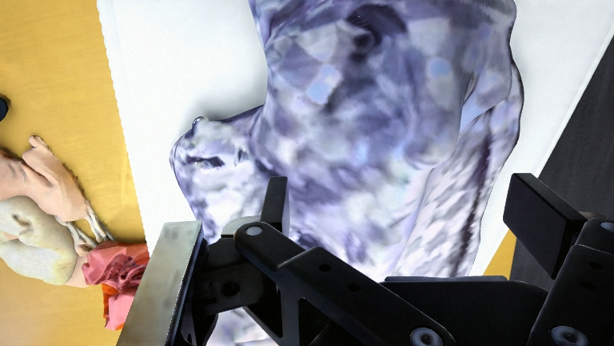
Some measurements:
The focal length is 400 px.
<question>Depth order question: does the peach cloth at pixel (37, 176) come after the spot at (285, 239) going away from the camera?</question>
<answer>yes</answer>
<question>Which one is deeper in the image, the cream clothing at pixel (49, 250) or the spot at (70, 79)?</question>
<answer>the cream clothing at pixel (49, 250)</answer>
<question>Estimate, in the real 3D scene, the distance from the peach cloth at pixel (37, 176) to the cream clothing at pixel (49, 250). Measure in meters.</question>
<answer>0.111 meters</answer>
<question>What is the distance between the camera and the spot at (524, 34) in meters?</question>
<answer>0.211 meters</answer>
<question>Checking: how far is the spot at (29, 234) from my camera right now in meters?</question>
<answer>0.461 meters</answer>
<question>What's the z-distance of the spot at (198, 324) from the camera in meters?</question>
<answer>0.113 meters</answer>
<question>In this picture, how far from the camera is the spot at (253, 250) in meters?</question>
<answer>0.106 meters</answer>
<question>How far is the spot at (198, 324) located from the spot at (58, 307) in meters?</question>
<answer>0.653 meters</answer>
